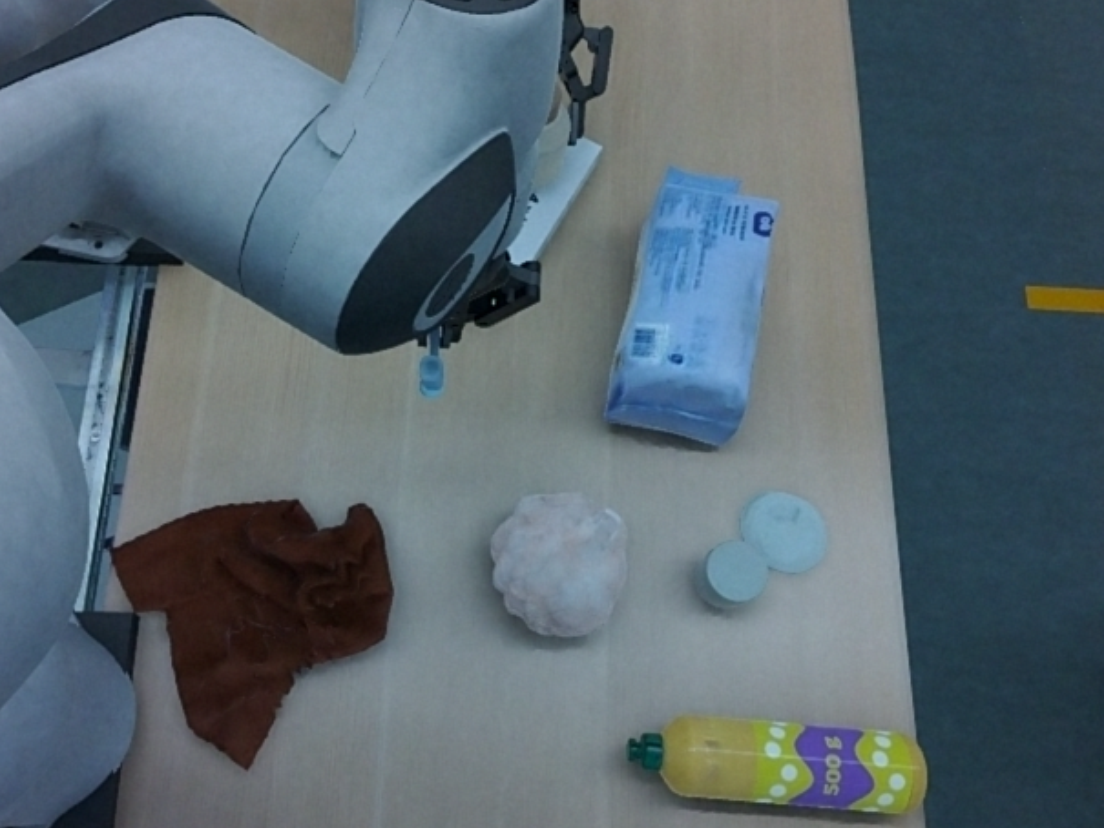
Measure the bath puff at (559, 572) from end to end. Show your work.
Physical size ≈ 11.9 cm
Opposite edges: (559, 492), (559, 636)
Size in the image = 636 - 492 = 144 px
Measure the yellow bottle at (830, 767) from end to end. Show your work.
Physical size ≈ 20.8 cm
Opposite edges: (662, 753), (926, 775)
Size in the image = √((926 - 662)² + (775 - 753)²) = 265 px
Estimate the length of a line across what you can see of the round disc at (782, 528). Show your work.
Physical size ≈ 8.3 cm
Opposite edges: (751, 497), (818, 563)
Size in the image = √((818 - 751)² + (563 - 497)²) = 94 px
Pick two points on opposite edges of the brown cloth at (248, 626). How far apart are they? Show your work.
Physical size ≈ 19.6 cm
Opposite edges: (171, 663), (388, 560)
Size in the image = √((388 - 171)² + (663 - 560)²) = 240 px
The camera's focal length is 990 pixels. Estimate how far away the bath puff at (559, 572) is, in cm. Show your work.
Distance from the camera = focal length · physical size / size in the image = 990 · 11.9 / 144 = 81.8 cm
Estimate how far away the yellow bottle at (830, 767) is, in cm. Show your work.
Distance from the camera = focal length · physical size / size in the image = 990 · 20.8 / 265 = 77.7 cm
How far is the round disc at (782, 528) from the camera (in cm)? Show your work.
Distance from the camera = focal length · physical size / size in the image = 990 · 8.3 / 94 = 87.4 cm
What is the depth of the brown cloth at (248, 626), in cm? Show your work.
Distance from the camera = focal length · physical size / size in the image = 990 · 19.6 / 240 = 80.8 cm
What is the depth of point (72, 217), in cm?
37.4
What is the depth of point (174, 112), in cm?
36.7
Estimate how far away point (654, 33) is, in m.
1.073
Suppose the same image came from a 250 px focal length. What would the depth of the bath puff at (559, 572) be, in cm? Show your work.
Distance from the camera = focal length · physical size / size in the image = 250 · 11.9 / 144 = 20.7 cm
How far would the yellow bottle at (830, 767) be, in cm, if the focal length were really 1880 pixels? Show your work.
Distance from the camera = focal length · physical size / size in the image = 1880 · 20.8 / 265 = 147.6 cm
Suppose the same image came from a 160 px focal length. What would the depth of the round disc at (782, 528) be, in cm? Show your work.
Distance from the camera = focal length · physical size / size in the image = 160 · 8.3 / 94 = 14.1 cm
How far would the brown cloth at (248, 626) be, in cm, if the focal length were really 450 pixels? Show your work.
Distance from the camera = focal length · physical size / size in the image = 450 · 19.6 / 240 = 36.8 cm
